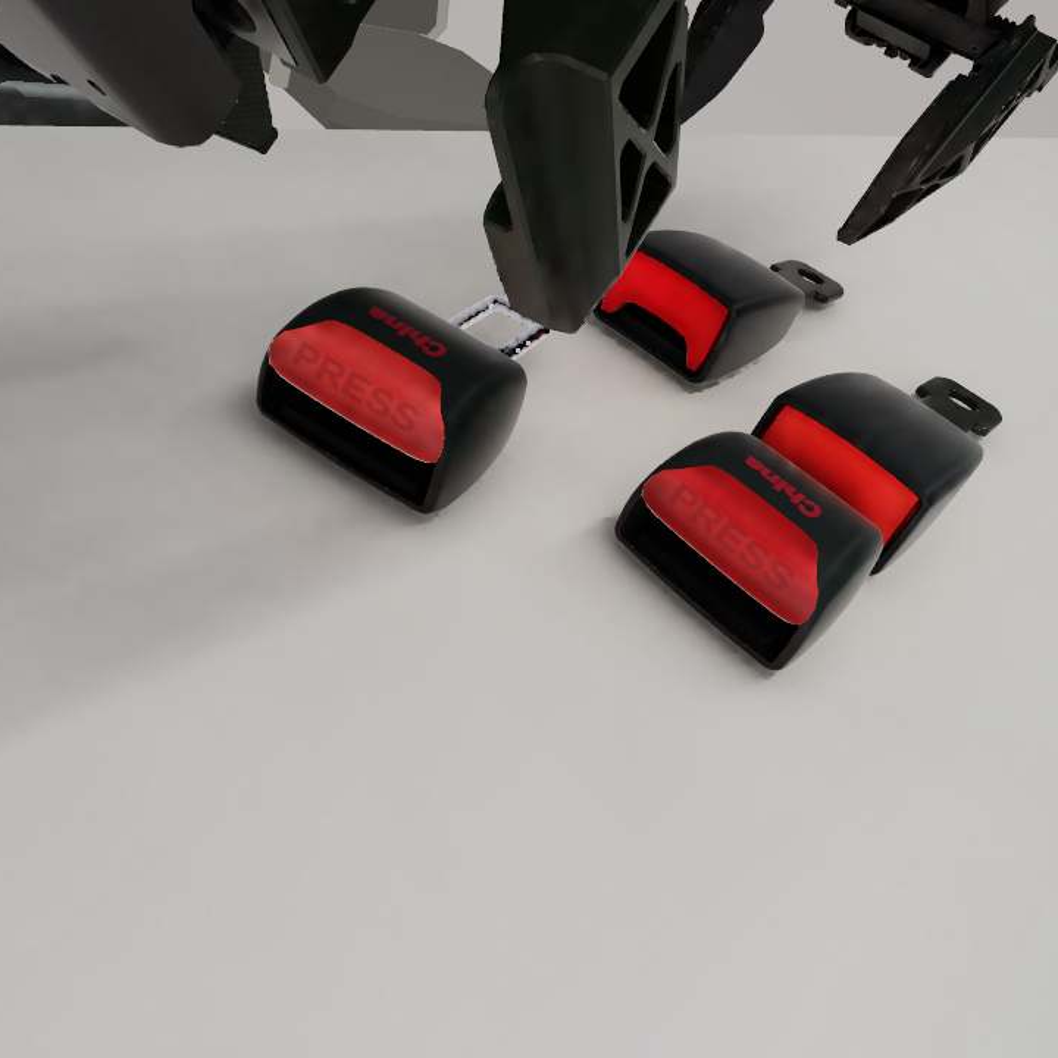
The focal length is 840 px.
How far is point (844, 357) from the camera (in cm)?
34.2
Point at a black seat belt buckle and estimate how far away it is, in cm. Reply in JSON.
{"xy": [684, 276], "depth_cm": 26.7}
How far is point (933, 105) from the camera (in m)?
0.250
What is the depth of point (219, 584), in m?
0.161
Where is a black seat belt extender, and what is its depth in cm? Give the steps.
Location: (423, 441)
Endpoints: (301, 311), (511, 434)
Size in pixels = √((511 - 301)² + (434 - 311)²) = 243 px
Real size ≈ 5.5 cm
Distance from the camera = focal length × real size / size in pixels = 840 × 5.5 / 243 = 19.0 cm
